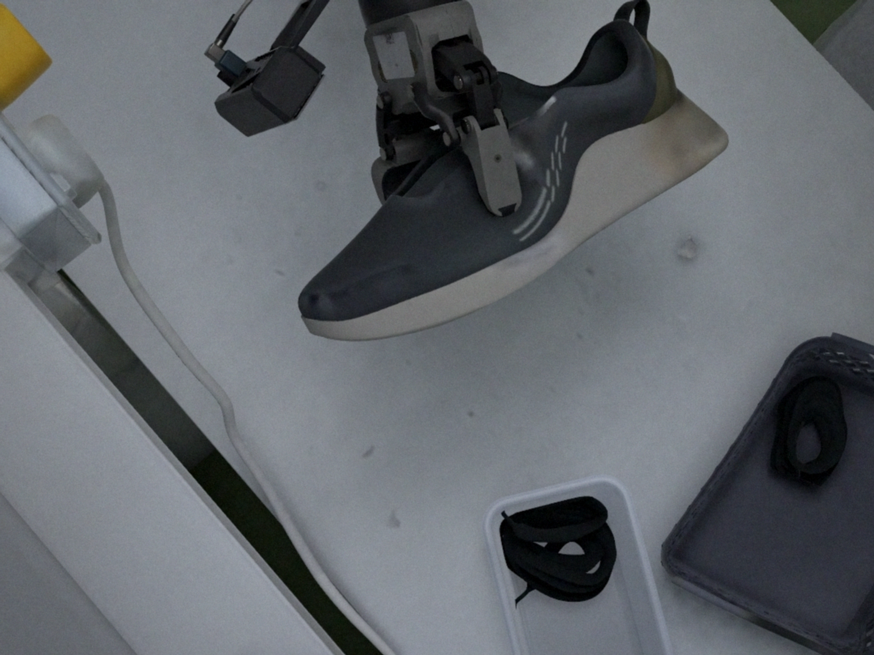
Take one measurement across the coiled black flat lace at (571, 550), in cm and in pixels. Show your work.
Real size ≈ 7.3 cm
Edges: (505, 563), (614, 542)
Size in the image = √((614 − 505)² + (563 − 542)²) = 111 px
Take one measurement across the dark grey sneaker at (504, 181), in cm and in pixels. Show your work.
Real size ≈ 25.8 cm
Edges: (301, 316), (672, 72)
Size in the image = √((672 − 301)² + (316 − 72)²) = 444 px
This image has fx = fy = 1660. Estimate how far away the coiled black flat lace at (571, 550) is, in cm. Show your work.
Distance from the camera = focal length × real size ÷ size in the image = 1660 × 7.3 ÷ 111 = 109.2 cm
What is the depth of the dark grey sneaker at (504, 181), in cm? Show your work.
Distance from the camera = focal length × real size ÷ size in the image = 1660 × 25.8 ÷ 444 = 96.5 cm
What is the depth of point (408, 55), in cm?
89.7
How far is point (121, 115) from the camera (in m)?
1.16
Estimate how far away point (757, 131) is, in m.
1.17
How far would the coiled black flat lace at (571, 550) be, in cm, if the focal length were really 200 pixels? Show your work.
Distance from the camera = focal length × real size ÷ size in the image = 200 × 7.3 ÷ 111 = 13.2 cm
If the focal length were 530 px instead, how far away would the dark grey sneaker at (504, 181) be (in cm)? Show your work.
Distance from the camera = focal length × real size ÷ size in the image = 530 × 25.8 ÷ 444 = 30.8 cm
